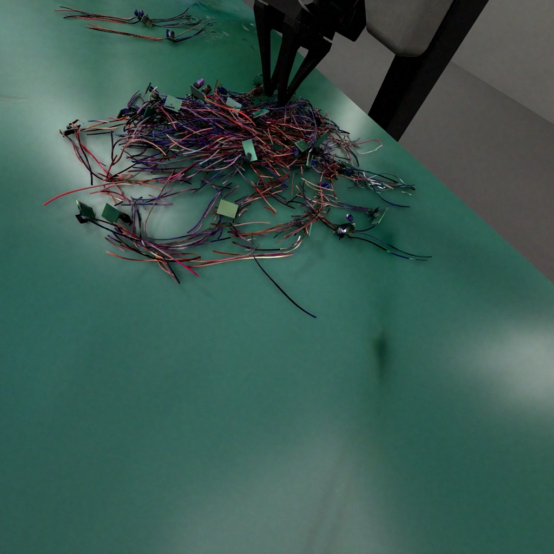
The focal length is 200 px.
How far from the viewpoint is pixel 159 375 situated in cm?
16.7

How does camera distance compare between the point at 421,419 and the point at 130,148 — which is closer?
the point at 421,419

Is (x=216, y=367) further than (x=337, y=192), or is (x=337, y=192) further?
(x=337, y=192)

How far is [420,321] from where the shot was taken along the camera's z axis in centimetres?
22.3

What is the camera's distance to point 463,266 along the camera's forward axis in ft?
0.88

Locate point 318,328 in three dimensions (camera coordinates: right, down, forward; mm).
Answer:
(41, 51, 204)

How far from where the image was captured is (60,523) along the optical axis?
0.13 metres

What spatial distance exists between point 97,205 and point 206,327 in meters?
0.19

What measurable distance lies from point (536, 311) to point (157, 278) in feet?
1.45

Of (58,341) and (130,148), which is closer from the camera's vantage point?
(58,341)

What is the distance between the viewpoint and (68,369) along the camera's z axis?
6.34 inches

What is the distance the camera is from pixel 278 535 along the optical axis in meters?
0.14

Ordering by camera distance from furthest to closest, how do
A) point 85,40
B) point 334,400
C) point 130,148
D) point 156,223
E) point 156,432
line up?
point 85,40 > point 130,148 > point 156,223 > point 334,400 > point 156,432

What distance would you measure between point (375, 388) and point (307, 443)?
2.99 inches

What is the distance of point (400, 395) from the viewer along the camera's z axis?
0.19 meters

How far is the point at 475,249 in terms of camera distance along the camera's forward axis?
0.28m

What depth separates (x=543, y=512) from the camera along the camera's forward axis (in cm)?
16.2

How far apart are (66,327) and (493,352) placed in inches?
16.29

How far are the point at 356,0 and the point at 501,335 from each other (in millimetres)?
420

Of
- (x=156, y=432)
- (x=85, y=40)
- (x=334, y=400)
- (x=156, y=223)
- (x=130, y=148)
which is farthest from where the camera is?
(x=85, y=40)

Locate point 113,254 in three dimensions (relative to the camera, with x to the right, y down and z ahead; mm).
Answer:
(-165, -23, 207)

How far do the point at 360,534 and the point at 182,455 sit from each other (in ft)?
0.45

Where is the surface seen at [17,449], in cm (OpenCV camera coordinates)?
(-17.5, 11.6, 13.8)
